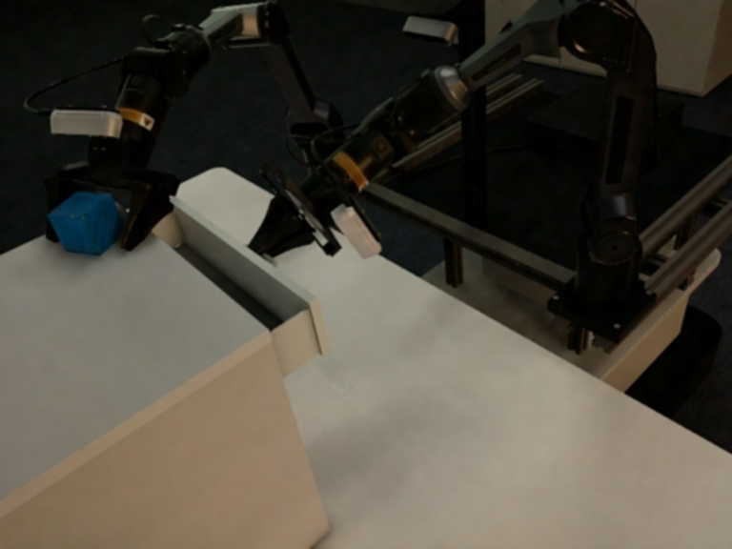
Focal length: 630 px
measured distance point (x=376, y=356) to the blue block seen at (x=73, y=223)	19.7 in
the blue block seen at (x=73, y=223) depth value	26.7 in
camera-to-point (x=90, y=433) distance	19.7 in
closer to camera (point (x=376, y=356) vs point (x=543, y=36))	point (x=543, y=36)
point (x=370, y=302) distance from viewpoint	43.6 in
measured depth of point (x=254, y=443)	24.5 in
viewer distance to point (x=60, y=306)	25.1 in
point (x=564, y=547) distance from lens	28.7 in
